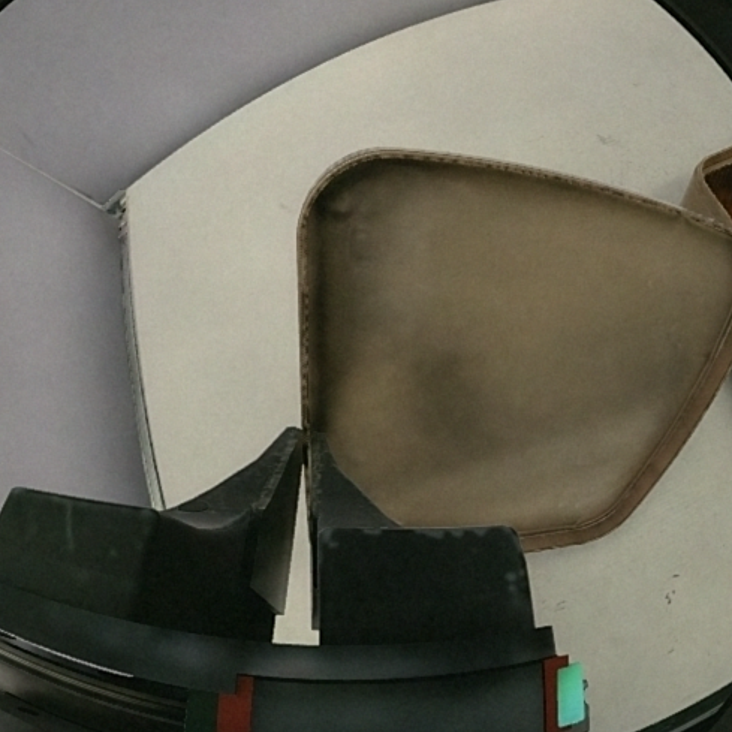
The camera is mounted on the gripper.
Camera-to-surface at [389, 304] range?
[A] 121 mm
[B] 85 mm
A
Calculate the distance from the surface at [550, 517] to the surface at [593, 325].
[A] 123 mm
[B] 79 mm
[C] 192 mm
[D] 298 mm
A
For my depth test, please say which of the surface at [367, 192] and the surface at [587, 695] is the farther object.
[A] the surface at [587, 695]
[B] the surface at [367, 192]
A
